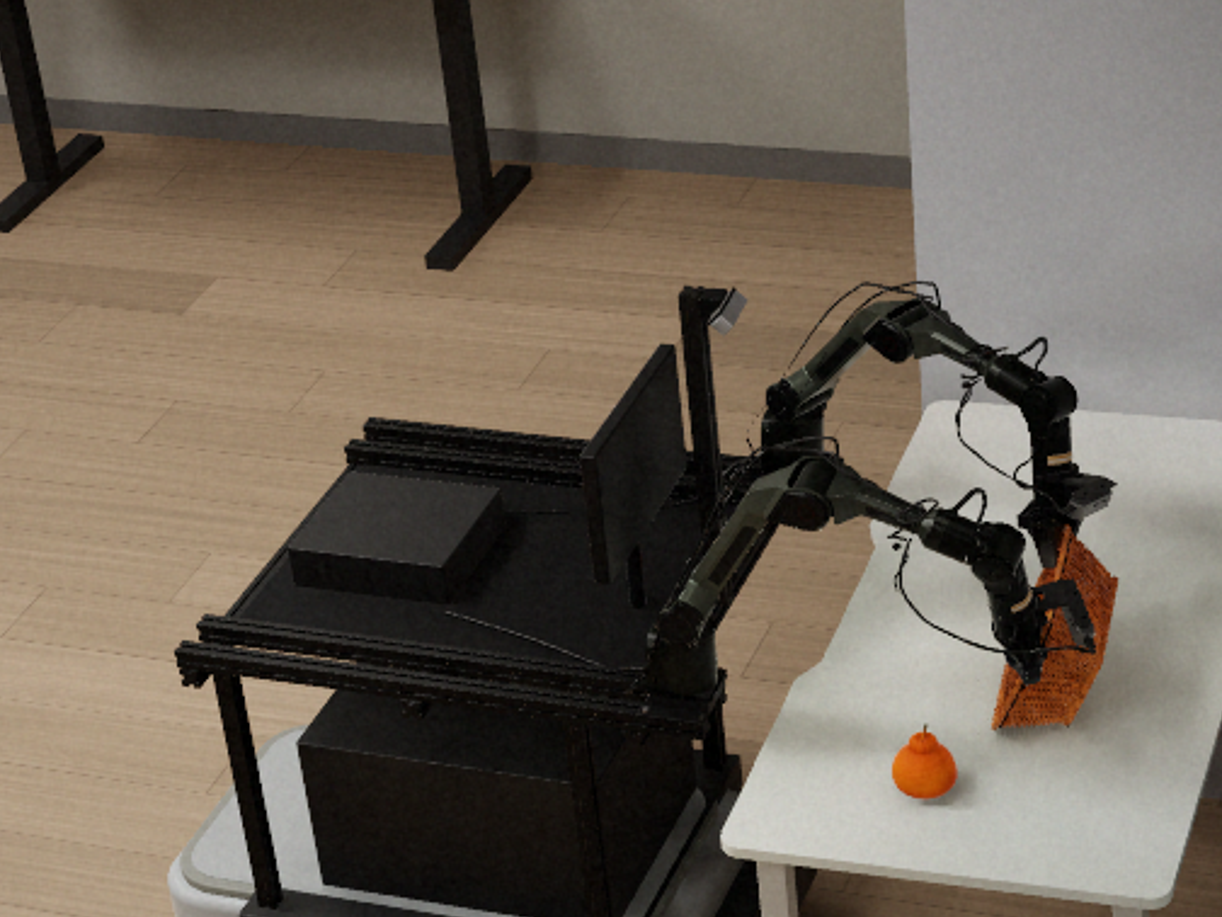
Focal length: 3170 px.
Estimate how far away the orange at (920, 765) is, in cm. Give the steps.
Real size ≈ 8.3 cm
Edge pixels: (903, 747), (947, 792)
Apparent size = √((947 - 903)² + (792 - 747)²) = 63 px
Distance from the camera = focal length × real size / apparent size = 3170 × 8.3 / 63 = 417.6 cm
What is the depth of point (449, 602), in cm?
472.8
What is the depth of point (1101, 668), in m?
4.449
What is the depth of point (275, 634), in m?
4.663
